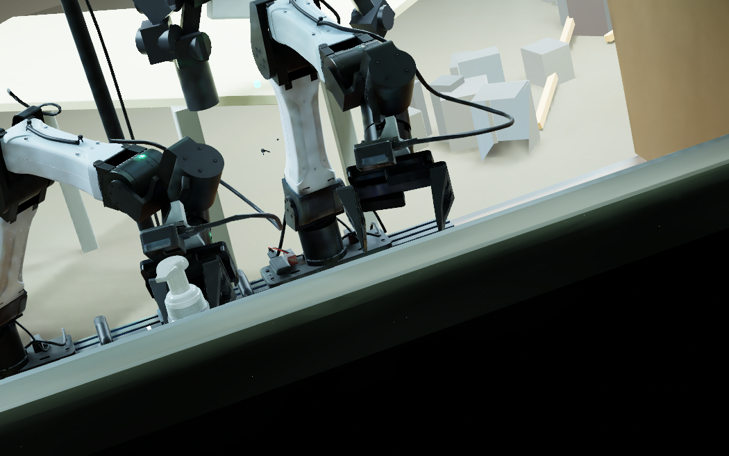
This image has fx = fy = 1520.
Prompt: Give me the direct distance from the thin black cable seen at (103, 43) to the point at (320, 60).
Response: Around 1.4 feet.

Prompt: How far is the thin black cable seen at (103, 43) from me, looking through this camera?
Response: Around 7.1 feet.

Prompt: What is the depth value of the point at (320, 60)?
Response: Around 6.2 feet.

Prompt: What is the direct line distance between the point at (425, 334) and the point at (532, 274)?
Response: Around 0.4 feet.

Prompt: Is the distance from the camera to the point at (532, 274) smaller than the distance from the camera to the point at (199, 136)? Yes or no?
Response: Yes.

